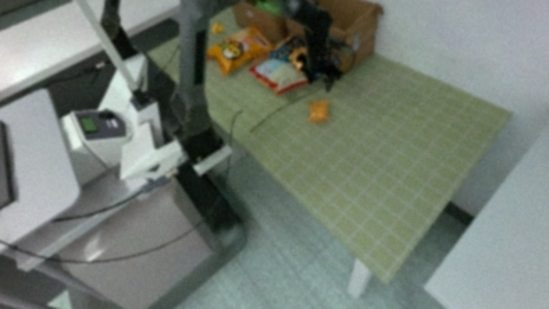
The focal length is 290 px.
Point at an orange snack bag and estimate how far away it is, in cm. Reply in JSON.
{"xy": [246, 50], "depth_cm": 108.5}
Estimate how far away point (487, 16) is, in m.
0.729
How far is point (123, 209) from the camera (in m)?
0.870
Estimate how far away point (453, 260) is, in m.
0.502
